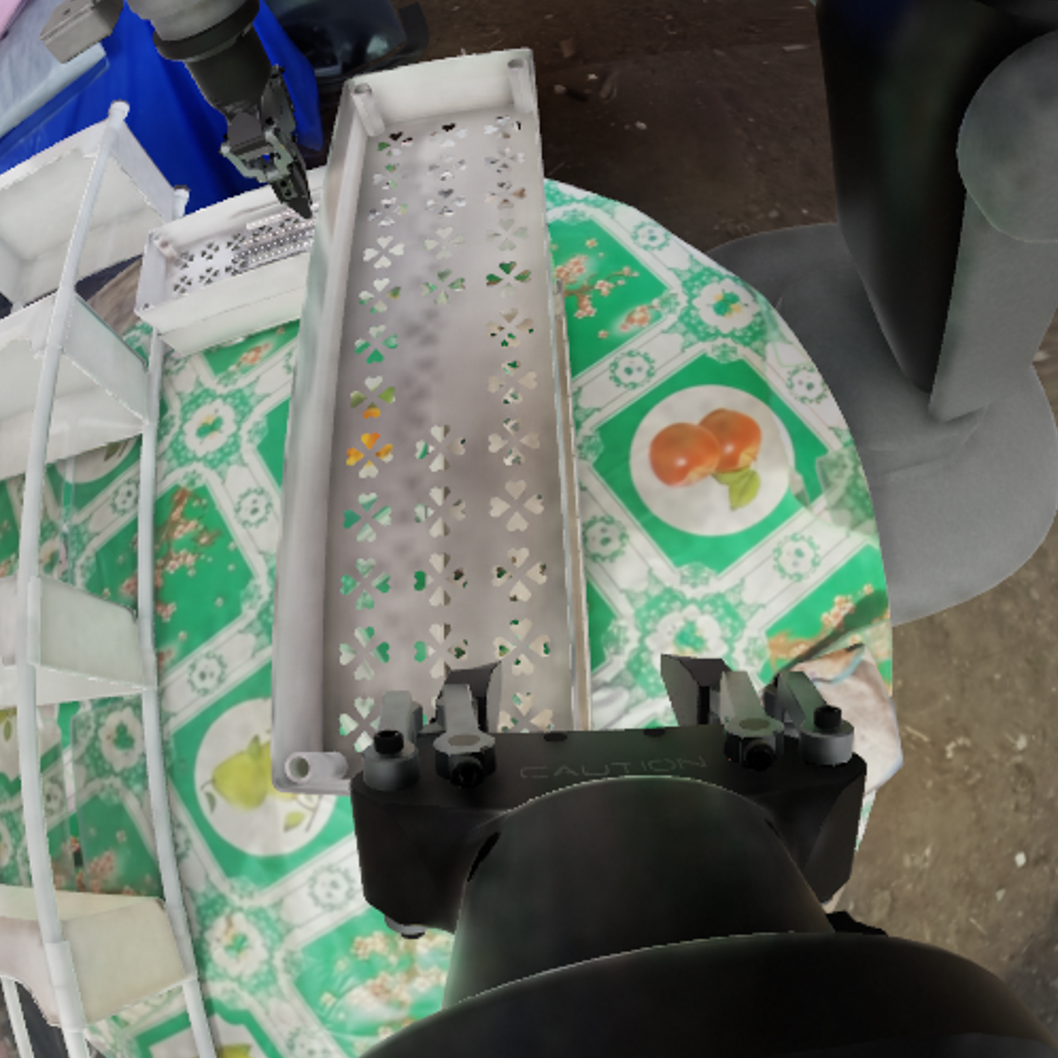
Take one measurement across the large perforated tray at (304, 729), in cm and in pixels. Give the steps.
Real span ~ 10.4 cm
Edges: (287, 430), (560, 415)
Span in the image = sqrt((560 - 287)**2 + (430 - 415)**2) = 273 px
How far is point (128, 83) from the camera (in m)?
0.804
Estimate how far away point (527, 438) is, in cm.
48.9
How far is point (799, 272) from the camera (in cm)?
81.3
